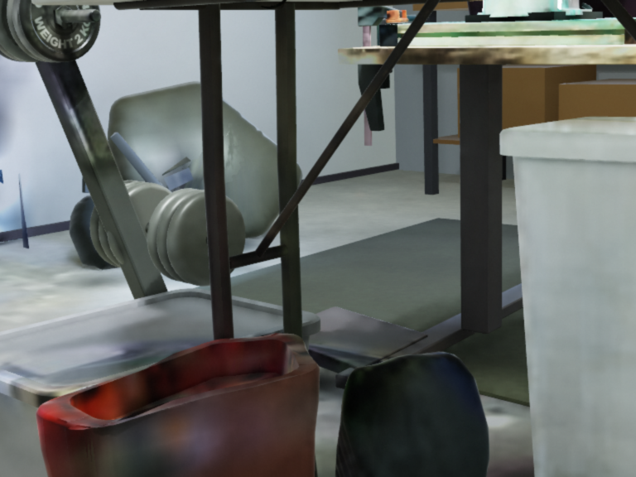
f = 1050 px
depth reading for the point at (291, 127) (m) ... 1.67
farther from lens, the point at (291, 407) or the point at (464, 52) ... point at (464, 52)
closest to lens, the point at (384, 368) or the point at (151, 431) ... point at (151, 431)
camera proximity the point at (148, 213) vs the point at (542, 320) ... point at (542, 320)
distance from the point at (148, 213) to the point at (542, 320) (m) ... 0.90
